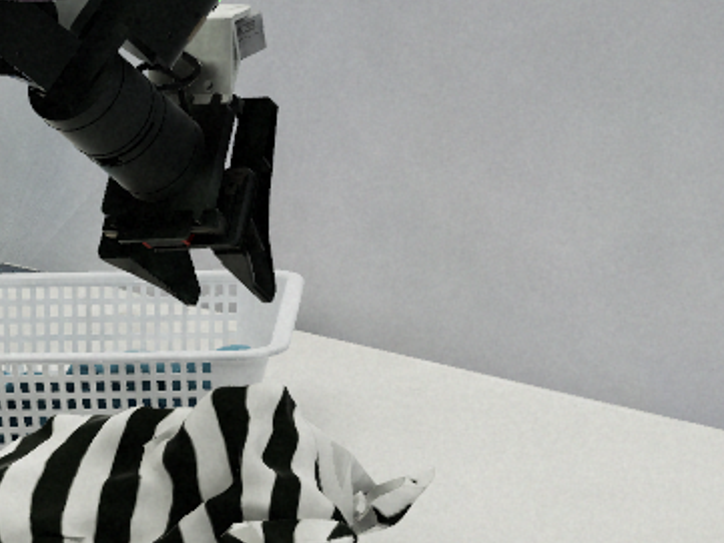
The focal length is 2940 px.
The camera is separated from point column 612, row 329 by 2.29m.
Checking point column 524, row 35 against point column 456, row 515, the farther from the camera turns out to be point column 524, row 35.
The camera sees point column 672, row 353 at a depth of 2.25m.
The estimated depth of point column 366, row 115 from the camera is 2.45m.
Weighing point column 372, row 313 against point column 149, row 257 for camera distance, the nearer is point column 149, row 257.
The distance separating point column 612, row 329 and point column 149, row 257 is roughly 0.61m.
